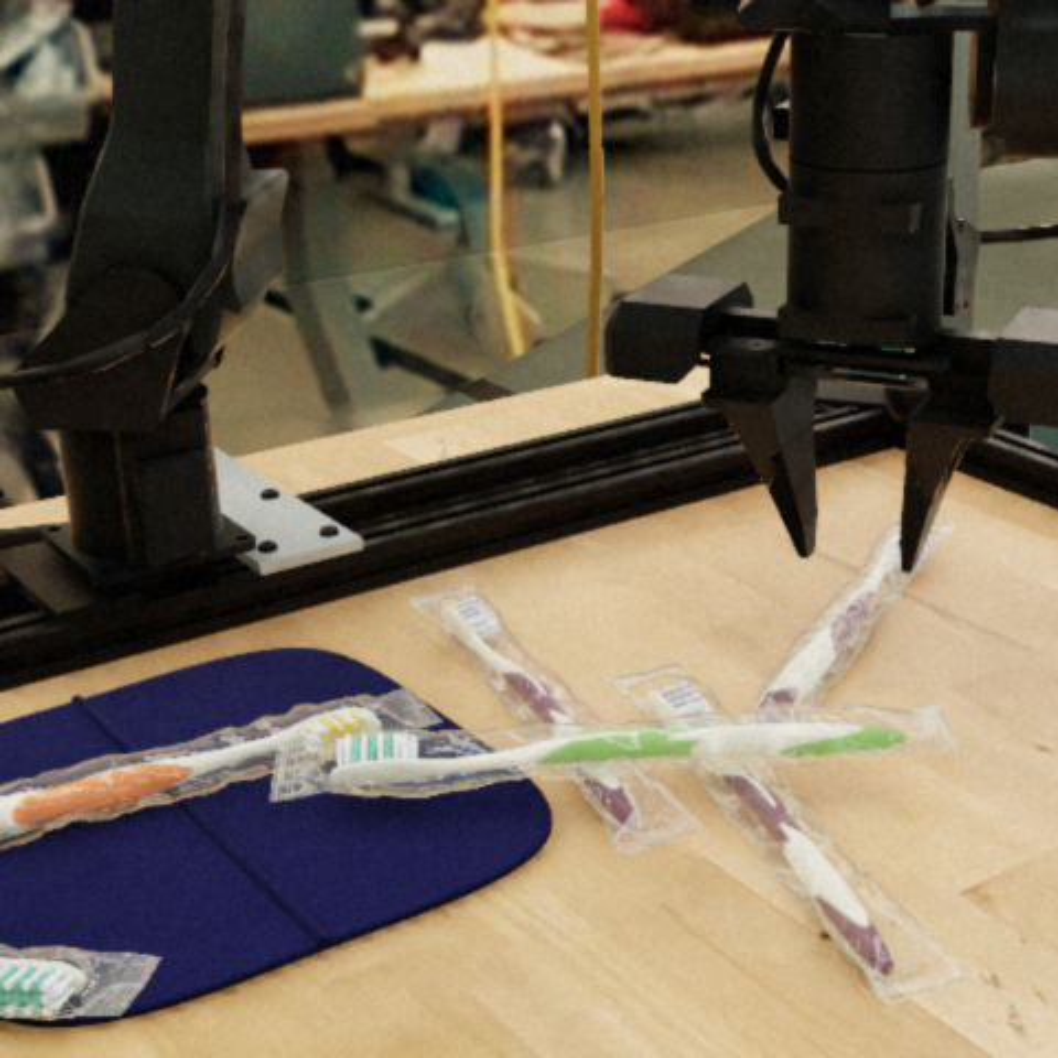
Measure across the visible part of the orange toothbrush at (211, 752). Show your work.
Physical size ~ 1.8 cm
Opposite edges: (207, 734), (221, 786)
Apparent size = sqrt((221 - 207)**2 + (786 - 734)**2) = 54 px
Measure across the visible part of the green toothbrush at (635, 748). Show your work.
Physical size ~ 21.8 cm
Opposite edges: (273, 770), (951, 729)
Apparent size = sqrt((951 - 273)**2 + (770 - 729)**2) = 679 px
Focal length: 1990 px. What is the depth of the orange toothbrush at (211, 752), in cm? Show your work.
Distance from the camera = focal length * physical size / apparent size = 1990 * 1.8 / 54 = 66.3 cm
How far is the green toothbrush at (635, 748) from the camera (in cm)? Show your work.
Distance from the camera = focal length * physical size / apparent size = 1990 * 21.8 / 679 = 63.9 cm
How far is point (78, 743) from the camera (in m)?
0.68
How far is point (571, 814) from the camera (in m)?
0.64
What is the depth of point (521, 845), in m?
0.62
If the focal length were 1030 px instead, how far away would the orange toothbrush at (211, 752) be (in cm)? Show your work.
Distance from the camera = focal length * physical size / apparent size = 1030 * 1.8 / 54 = 34.3 cm
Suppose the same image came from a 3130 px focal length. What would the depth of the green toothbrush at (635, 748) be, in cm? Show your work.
Distance from the camera = focal length * physical size / apparent size = 3130 * 21.8 / 679 = 100.5 cm
